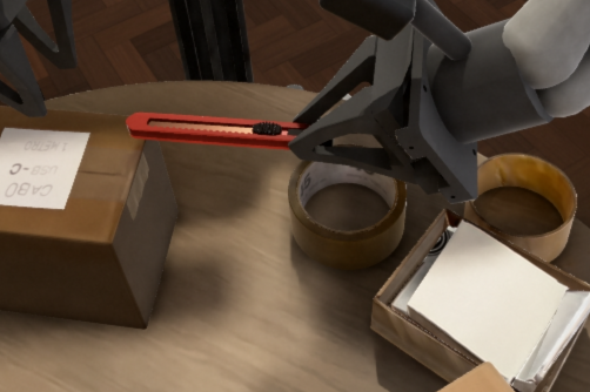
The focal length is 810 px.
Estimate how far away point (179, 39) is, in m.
1.165
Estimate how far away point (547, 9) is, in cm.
38.4
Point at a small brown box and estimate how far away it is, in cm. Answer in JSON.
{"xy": [24, 238], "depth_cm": 55.1}
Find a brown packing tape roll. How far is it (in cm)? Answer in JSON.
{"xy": [384, 242], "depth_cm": 62.7}
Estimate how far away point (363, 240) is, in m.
0.612
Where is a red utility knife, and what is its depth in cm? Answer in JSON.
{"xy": [269, 139], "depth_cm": 48.8}
